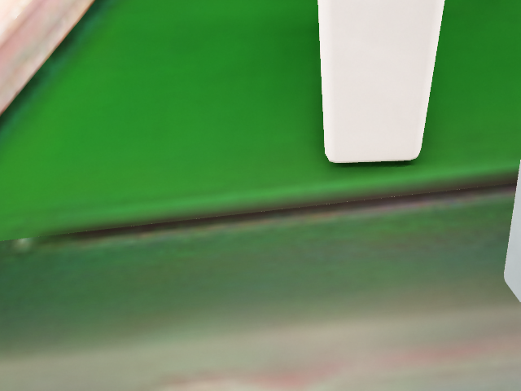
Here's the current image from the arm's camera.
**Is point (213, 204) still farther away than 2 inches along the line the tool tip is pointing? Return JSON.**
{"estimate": true}

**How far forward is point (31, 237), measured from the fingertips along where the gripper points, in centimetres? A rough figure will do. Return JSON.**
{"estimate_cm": 9}

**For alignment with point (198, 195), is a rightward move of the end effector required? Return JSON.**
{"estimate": false}

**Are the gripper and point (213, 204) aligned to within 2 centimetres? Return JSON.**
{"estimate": false}

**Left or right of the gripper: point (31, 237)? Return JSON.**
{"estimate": "left"}

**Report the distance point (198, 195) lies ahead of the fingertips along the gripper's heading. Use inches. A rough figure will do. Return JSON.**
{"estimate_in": 4}

